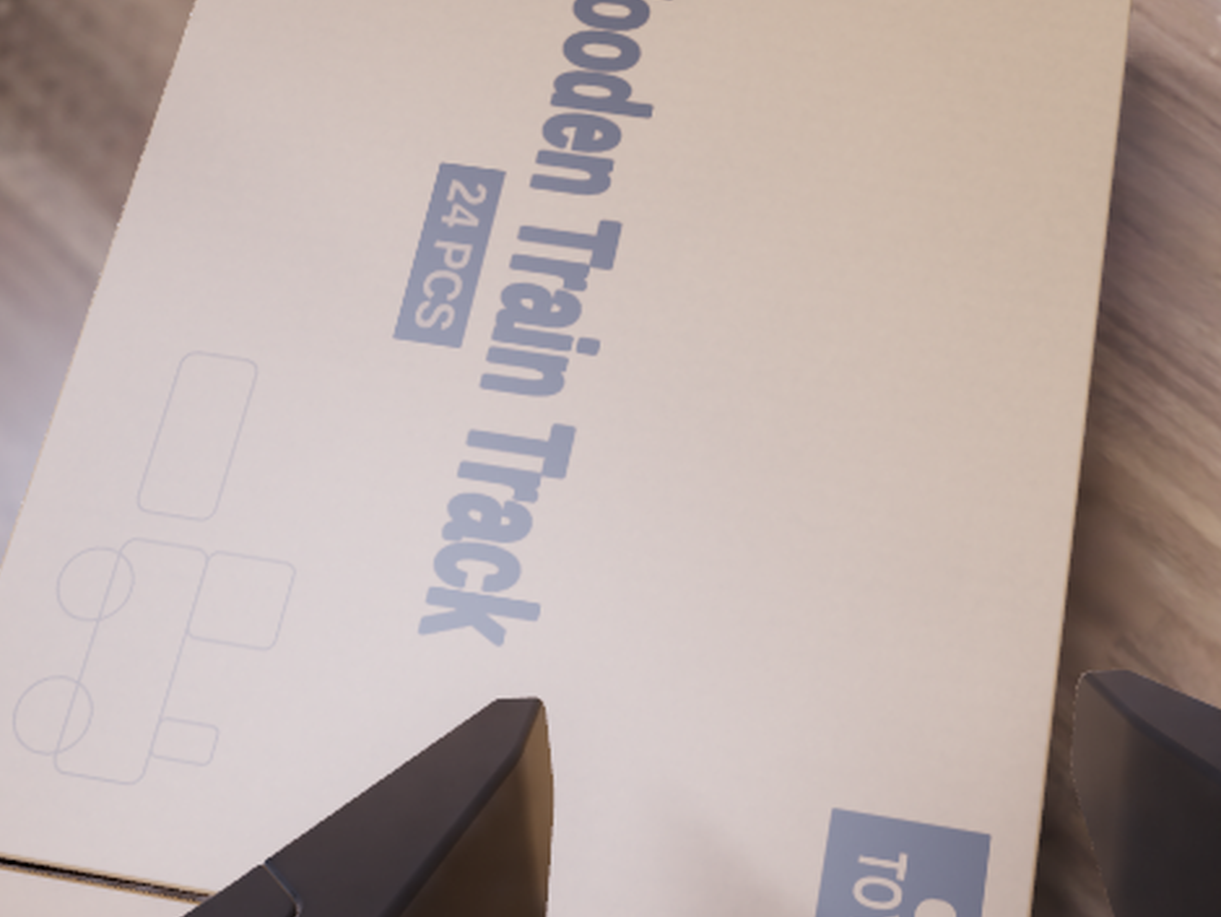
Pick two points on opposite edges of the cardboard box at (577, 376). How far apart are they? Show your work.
Physical size ≈ 14.0 cm
Opposite edges: (85, 318), (1083, 436)
Size in the image = sqrt((1083 - 85)^2 + (436 - 318)^2) = 1005 px
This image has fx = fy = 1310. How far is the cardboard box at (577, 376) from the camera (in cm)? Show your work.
Distance = focal length * physical size / size in the image = 1310 * 14.0 / 1005 = 18.2 cm
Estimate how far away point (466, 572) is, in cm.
17.3
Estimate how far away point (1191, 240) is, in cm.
25.6
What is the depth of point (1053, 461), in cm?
17.6
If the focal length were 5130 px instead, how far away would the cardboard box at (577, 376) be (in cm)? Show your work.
Distance = focal length * physical size / size in the image = 5130 * 14.0 / 1005 = 71.5 cm
